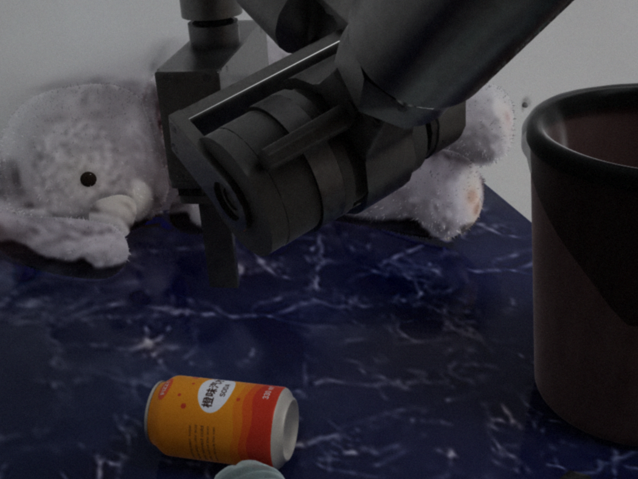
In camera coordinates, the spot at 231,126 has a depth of 37.3 centimeters.
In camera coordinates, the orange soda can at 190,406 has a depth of 65.3 centimeters.
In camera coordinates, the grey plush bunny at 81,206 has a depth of 98.1 centimeters.
